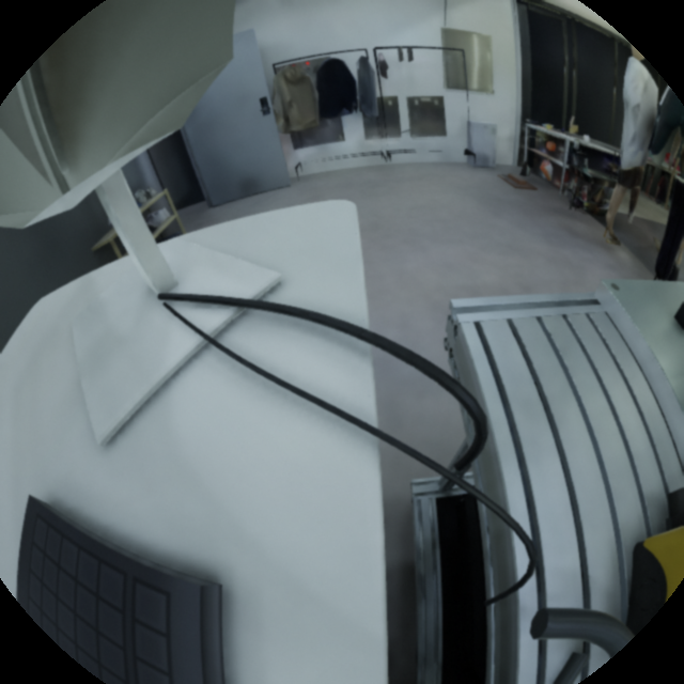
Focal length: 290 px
Operator: What's the camera's distance to the spot at pixel (364, 653)? Answer in cm.
Robot: 5.6 cm
Operator: Estimate depth: the spot at pixel (542, 449). Answer in cm.
Robot: 13.8 cm
Operator: Depth reading at the spot at pixel (572, 473)? Answer in cm.
Robot: 12.2 cm
Operator: What distance separates the spot at pixel (49, 395) from the camera? Answer in cm.
Robot: 16.4 cm
Operator: Depth to the spot at pixel (325, 244), please. Answer in cm.
Robot: 22.8 cm
Operator: which one is more distant the spot at pixel (276, 453) or the spot at pixel (166, 384)
Robot: the spot at pixel (166, 384)
Operator: Determine the distance from the spot at pixel (364, 653) to the spot at pixel (542, 449). Answer in cm.
Robot: 14.7 cm
